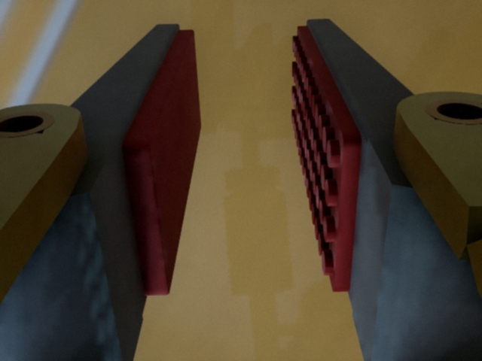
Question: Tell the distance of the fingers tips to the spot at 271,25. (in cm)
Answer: 6.1

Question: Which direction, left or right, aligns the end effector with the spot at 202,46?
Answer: left

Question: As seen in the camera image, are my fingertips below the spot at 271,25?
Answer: yes

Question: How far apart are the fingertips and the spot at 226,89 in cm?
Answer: 5.9

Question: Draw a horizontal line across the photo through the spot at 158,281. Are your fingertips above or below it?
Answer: above

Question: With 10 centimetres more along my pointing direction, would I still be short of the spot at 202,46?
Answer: no

